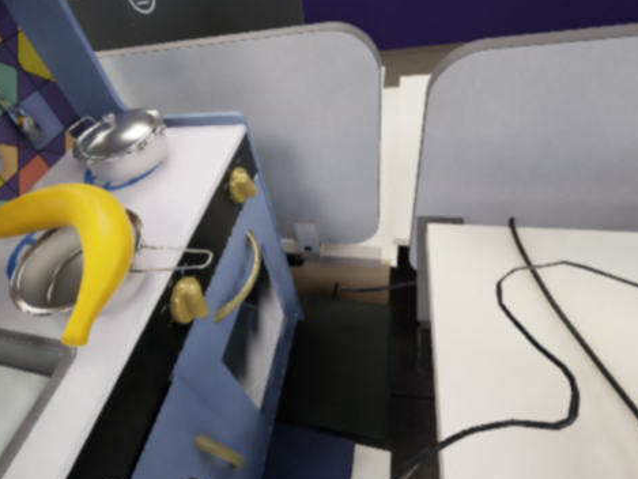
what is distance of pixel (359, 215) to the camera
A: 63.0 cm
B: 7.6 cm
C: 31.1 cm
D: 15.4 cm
A
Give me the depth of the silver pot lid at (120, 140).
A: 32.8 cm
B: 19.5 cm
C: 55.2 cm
A
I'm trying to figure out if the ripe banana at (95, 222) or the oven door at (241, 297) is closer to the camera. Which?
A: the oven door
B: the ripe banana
B
